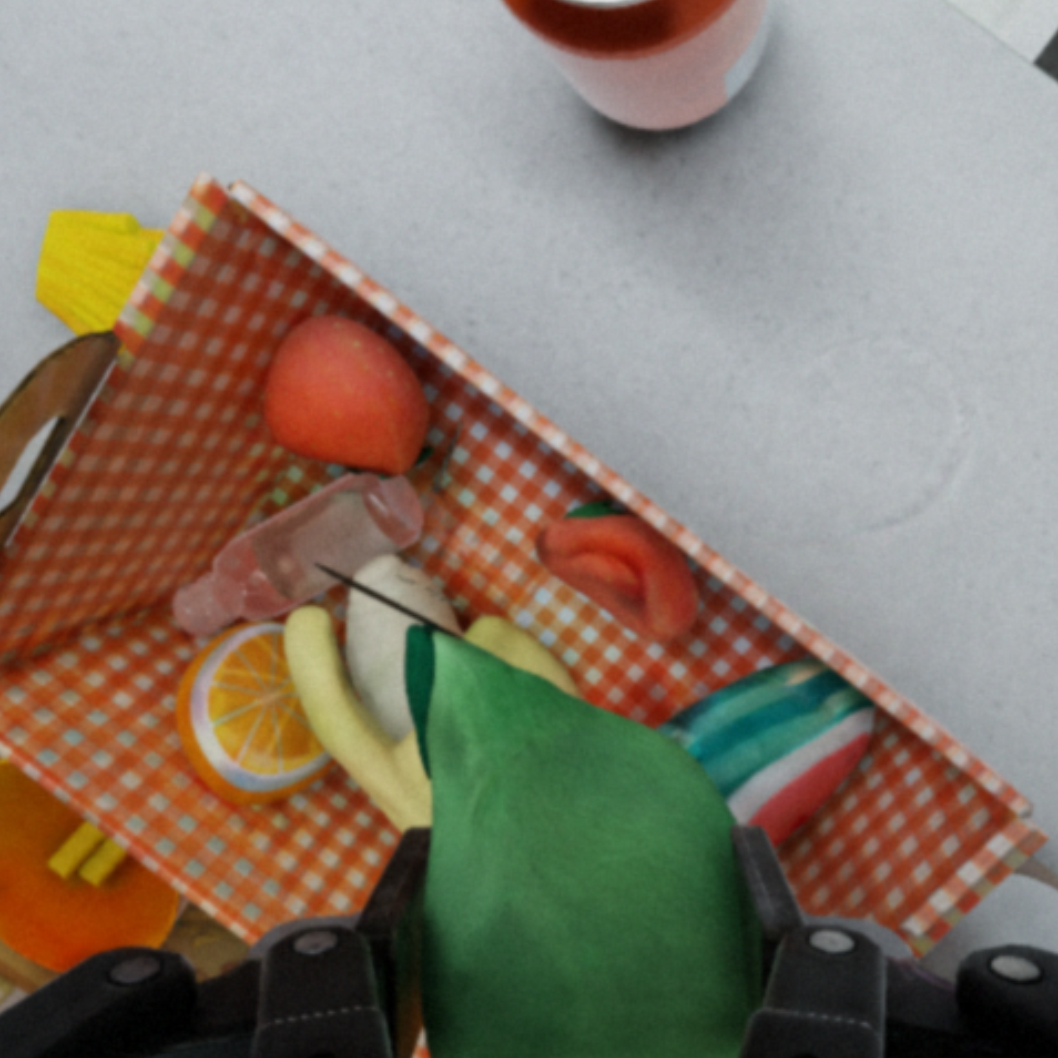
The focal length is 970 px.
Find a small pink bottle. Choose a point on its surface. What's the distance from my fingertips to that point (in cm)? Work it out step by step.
Where the fingertips would meet: at (584, 879), depth ≈ 15.9 cm
Small pink bottle: at (260, 584), depth ≈ 32.6 cm
Ahead = object depth - fingertip depth = 32.6 - 15.9 = 16.7 cm
Right of the fingertips ≈ -11.2 cm
Down from the fingertips ≈ -3.8 cm
Distance = √(ahead² + right² + down²) = √(16.7² + (-11.2)² + (-3.8)²) = 20.5 cm
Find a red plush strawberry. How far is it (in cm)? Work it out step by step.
Position in the image: (595, 560)
Edge pixels: (558, 519), (696, 617)
Apparent size = √((696 - 558)² + (617 - 519)²) = 169 px
True size ≈ 5.3 cm
Depth = focal length · true size / apparent size = 970 · 5.3 / 169 = 30.4 cm
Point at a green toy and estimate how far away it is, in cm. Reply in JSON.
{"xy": [595, 879], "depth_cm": 13.2}
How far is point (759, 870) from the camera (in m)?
0.14
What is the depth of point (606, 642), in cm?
34.5
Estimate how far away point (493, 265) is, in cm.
32.6
